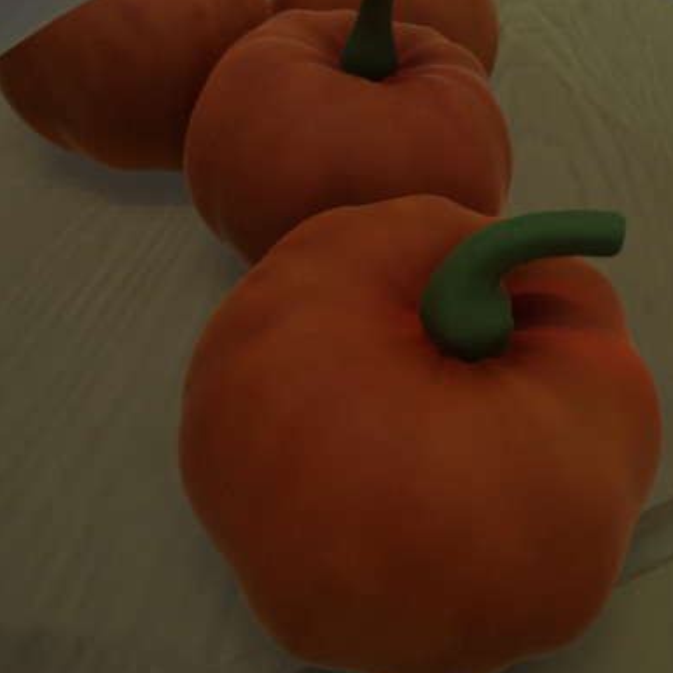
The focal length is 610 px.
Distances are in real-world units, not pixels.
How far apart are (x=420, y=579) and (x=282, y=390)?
0.094 ft

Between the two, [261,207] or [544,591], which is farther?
[261,207]

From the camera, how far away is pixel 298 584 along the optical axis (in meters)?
0.078

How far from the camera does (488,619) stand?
0.075m

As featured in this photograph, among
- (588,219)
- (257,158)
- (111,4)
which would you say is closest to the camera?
(588,219)

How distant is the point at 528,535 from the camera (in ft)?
0.240

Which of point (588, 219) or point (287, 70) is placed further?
point (287, 70)

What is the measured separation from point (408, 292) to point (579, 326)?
27 millimetres

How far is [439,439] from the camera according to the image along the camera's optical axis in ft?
0.244

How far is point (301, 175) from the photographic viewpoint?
126 mm

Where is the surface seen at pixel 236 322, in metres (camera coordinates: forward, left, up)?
(0.090, 0.014, 0.002)

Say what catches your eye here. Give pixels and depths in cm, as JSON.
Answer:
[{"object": "orange pumpkin", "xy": [458, 542], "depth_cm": 7.1}]

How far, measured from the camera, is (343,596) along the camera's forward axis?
7.6 cm

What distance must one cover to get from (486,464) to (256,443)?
30 millimetres

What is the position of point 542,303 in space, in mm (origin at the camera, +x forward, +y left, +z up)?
(92, -32, 5)

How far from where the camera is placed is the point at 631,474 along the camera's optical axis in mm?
83

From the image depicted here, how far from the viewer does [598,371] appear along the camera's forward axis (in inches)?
3.30
